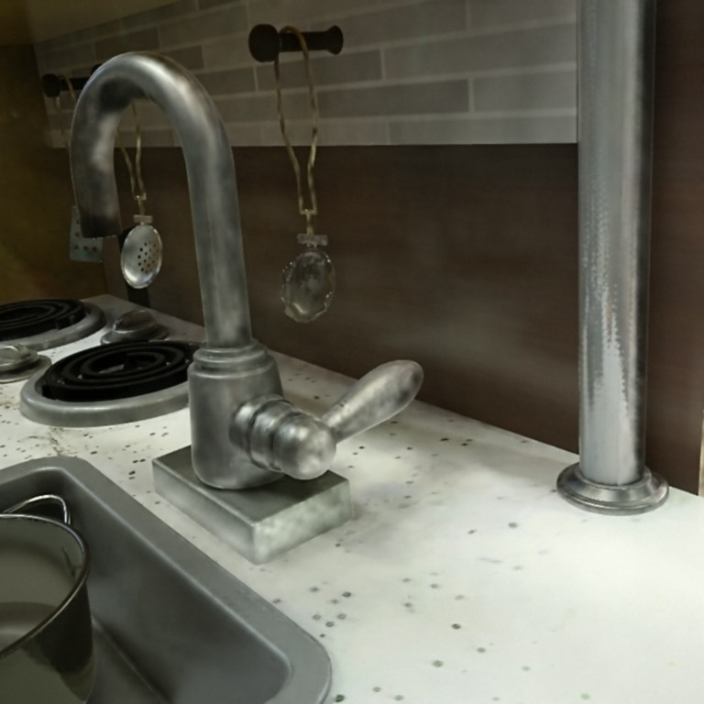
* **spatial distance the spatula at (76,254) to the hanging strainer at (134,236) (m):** 0.089
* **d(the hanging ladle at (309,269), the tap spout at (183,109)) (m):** 0.135
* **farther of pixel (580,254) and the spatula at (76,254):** spatula at (76,254)
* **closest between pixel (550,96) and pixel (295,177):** pixel (550,96)
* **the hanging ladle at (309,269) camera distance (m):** 0.430
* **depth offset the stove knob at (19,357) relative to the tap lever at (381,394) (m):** 0.237
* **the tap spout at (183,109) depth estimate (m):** 0.311
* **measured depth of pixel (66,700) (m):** 0.320
